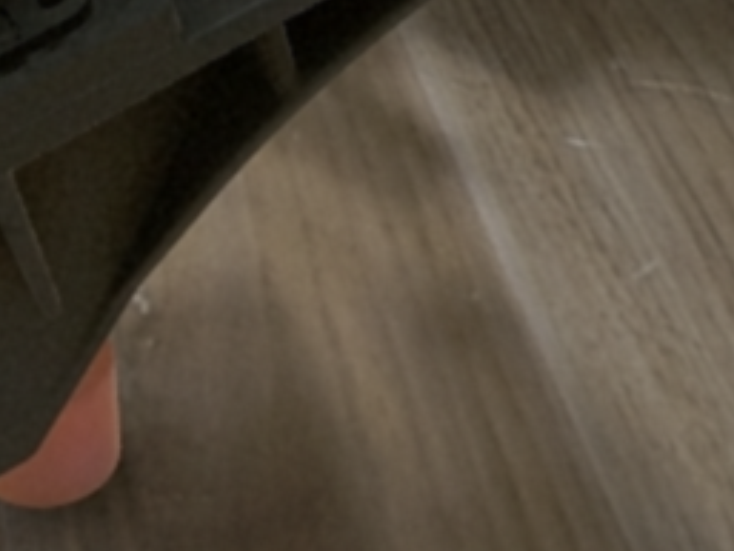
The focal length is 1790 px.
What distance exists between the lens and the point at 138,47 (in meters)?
0.20

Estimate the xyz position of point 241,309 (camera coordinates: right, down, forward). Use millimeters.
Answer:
(-24, 7, 347)

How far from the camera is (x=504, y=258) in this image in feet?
1.19

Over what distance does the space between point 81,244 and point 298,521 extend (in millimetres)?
86

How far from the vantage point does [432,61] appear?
0.41 m

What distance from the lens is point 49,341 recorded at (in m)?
0.25

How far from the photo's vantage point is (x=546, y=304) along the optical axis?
355 mm

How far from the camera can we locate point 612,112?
1.314ft

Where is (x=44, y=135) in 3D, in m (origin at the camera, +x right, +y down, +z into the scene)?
(-0.036, -0.016, 0.203)

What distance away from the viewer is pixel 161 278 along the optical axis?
35.2 centimetres

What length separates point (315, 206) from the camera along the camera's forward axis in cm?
37.1

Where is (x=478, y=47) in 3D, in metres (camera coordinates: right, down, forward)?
(0.025, -0.052, 0.415)

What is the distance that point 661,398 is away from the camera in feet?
1.11
